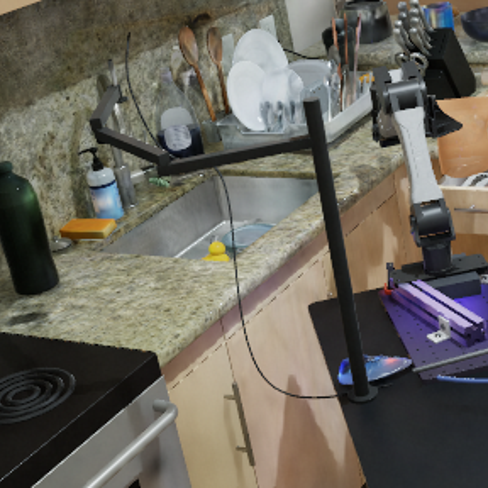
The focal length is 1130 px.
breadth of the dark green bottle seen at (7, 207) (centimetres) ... 9
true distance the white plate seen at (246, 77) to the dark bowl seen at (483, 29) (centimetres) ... 72
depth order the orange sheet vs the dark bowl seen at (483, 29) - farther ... dark bowl
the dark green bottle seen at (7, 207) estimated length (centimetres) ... 26
